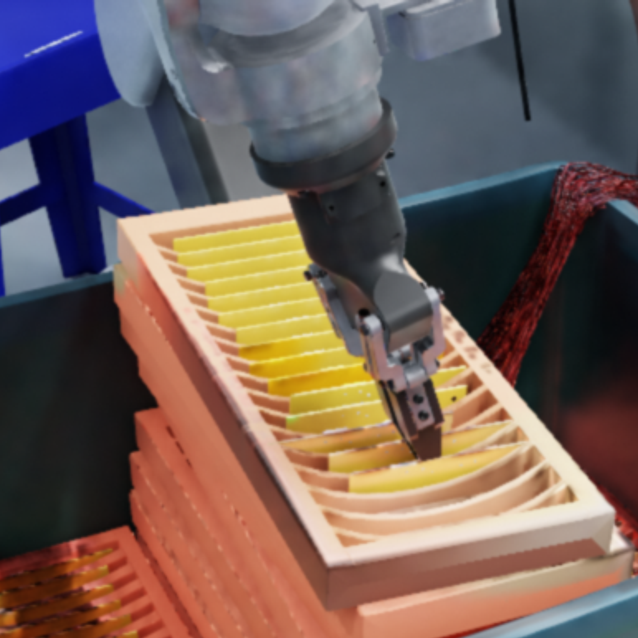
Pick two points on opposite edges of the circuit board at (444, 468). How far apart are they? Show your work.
Real span ≈ 8.5 cm
Endpoints: (348, 487), (502, 457)
Span in pixels = √((502 − 348)² + (487 − 457)²) = 157 px
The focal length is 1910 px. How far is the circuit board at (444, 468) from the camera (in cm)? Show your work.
Depth = focal length × real span / span in pixels = 1910 × 8.5 / 157 = 103.4 cm
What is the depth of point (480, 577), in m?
0.935
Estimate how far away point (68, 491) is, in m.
1.284
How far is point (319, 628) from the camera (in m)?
1.037
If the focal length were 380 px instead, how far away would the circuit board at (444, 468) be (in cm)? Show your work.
Depth = focal length × real span / span in pixels = 380 × 8.5 / 157 = 20.6 cm
